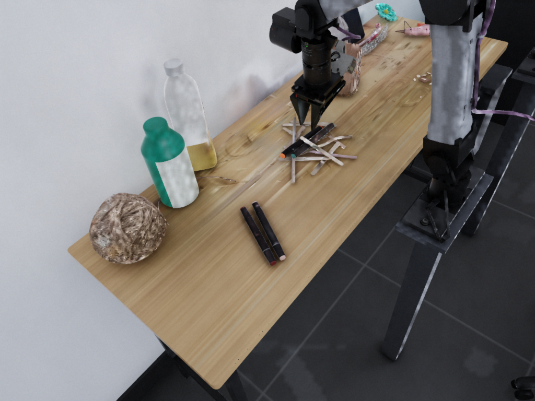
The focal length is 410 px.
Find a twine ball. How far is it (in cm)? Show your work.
Pixel: (128, 237)
Edges: (90, 223), (164, 235)
Size in pixels = √((164 − 90)² + (235 − 223)²) = 75 px
Real size ≈ 12.6 cm
Depth = focal length × real size / size in pixels = 410 × 12.6 / 75 = 68.9 cm
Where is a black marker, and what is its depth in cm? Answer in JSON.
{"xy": [263, 221], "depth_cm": 77.6}
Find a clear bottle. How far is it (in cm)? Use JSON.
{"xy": [190, 126], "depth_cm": 81.2}
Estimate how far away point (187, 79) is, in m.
0.765
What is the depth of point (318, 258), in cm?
72.7
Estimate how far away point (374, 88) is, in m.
1.064
